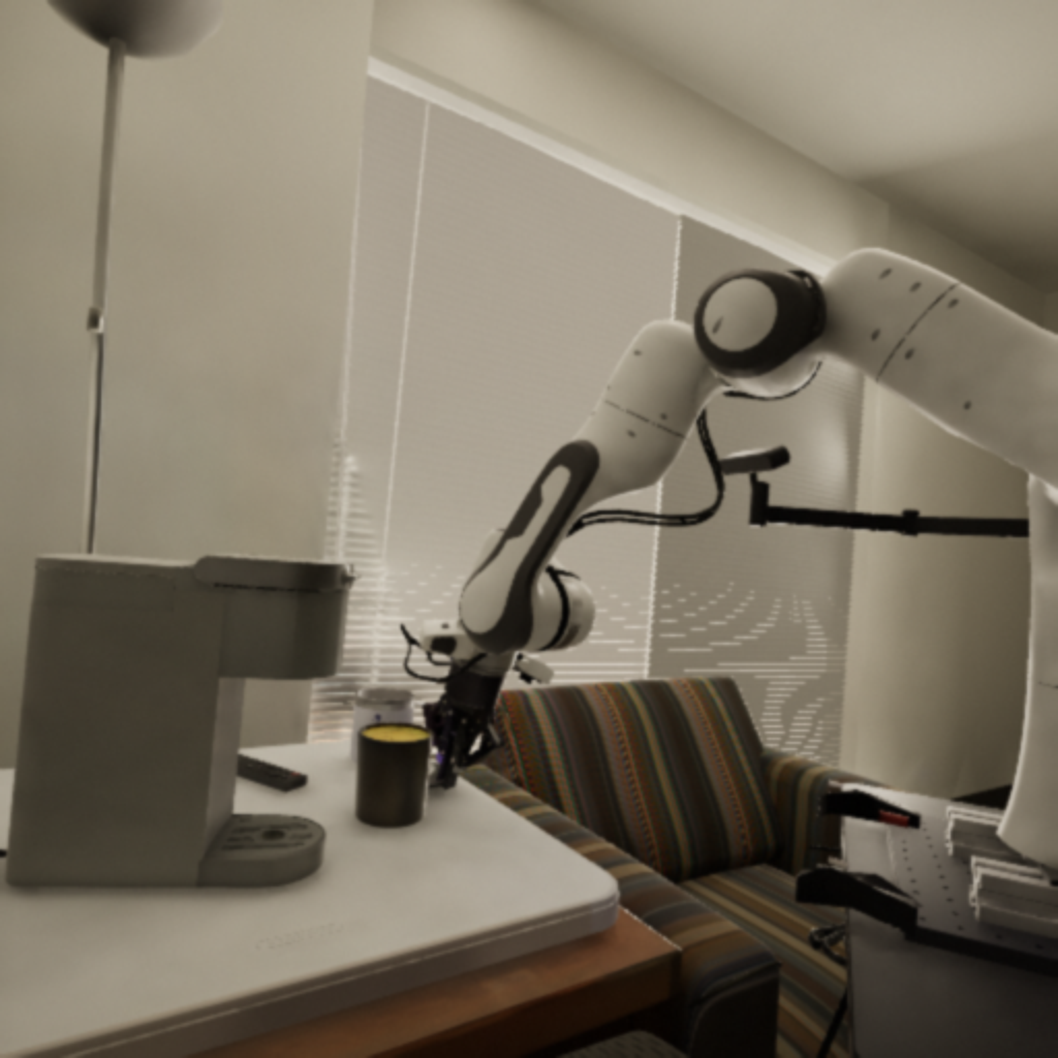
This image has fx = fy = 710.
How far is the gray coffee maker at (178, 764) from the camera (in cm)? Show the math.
Real size ≈ 30.0 cm
Opposite edges: (167, 888), (198, 560)
Apparent size = √((198 − 167)² + (888 − 560)²) = 329 px
Depth = focal length × real size / apparent size = 710 × 30.0 / 329 = 64.7 cm
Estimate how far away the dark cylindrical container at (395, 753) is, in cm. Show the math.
Real size ≈ 13.2 cm
Opposite edges: (390, 828), (396, 721)
Apparent size = √((396 − 390)² + (828 − 721)²) = 107 px
Depth = focal length × real size / apparent size = 710 × 13.2 / 107 = 87.6 cm
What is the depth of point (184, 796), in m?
0.650
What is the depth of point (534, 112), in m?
1.842
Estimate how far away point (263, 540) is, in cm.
149.2
